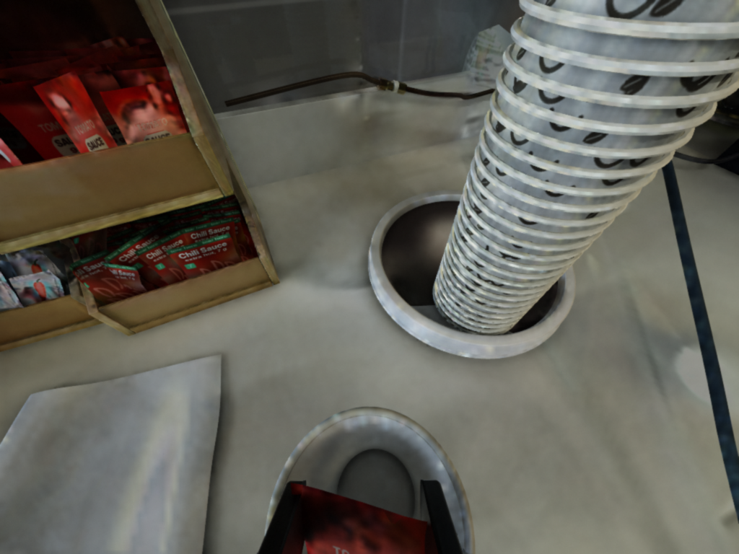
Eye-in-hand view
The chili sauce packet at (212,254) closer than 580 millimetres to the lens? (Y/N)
Y.
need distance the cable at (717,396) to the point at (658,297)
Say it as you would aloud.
One hundred ninety-eight millimetres.
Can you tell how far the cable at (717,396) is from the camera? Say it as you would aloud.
One hundred sixty-two millimetres.
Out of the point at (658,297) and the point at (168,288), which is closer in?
The point at (168,288).
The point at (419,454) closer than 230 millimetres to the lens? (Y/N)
Y.
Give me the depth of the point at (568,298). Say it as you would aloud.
Two hundred seventy millimetres.
